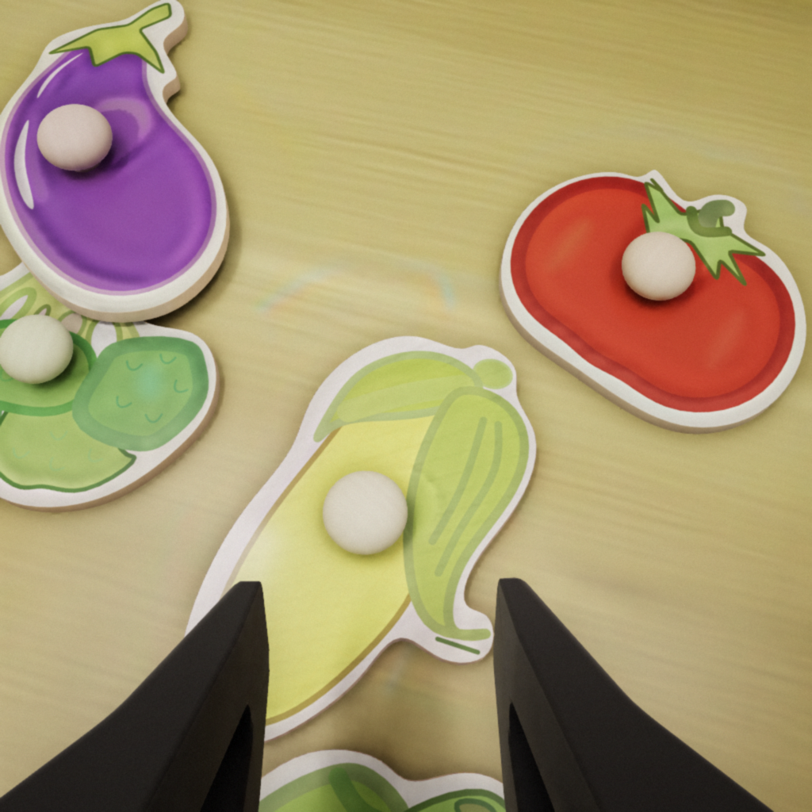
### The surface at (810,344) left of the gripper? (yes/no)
no

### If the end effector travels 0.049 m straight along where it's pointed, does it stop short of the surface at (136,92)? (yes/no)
yes

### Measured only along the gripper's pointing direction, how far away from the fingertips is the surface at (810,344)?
0.071 m

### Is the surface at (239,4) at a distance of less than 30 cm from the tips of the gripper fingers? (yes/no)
yes

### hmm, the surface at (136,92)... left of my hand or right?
left

